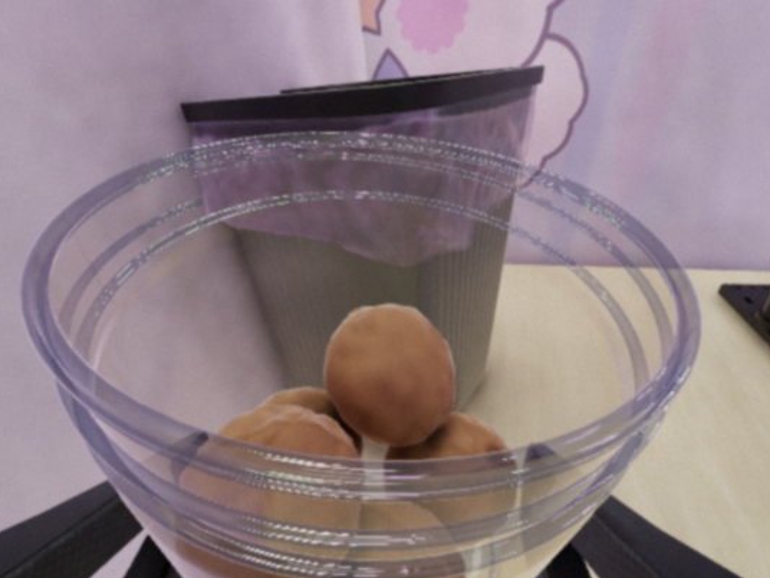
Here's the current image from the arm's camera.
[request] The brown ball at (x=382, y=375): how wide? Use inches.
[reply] Roughly 1.3 inches.
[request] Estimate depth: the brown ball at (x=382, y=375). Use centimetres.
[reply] Depth: 8.7 centimetres.
